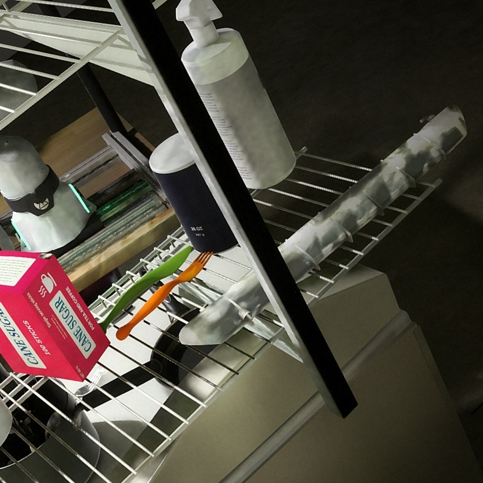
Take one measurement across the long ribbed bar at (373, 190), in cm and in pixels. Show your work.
Actual size ≈ 4.5 cm
Endpoints: (362, 178), (387, 206)
Size in the image = sqrt((387 - 362)^2 + (206 - 178)^2) = 38 px
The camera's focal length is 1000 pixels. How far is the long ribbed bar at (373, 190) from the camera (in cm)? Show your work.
Depth = focal length * actual size / size in the image = 1000 * 4.5 / 38 = 118.4 cm
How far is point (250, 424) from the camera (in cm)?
138.1
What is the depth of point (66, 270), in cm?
209.5
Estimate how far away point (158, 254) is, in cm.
134.0
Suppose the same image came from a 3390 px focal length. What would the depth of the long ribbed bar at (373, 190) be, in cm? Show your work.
Depth = focal length * actual size / size in the image = 3390 * 4.5 / 38 = 401.4 cm
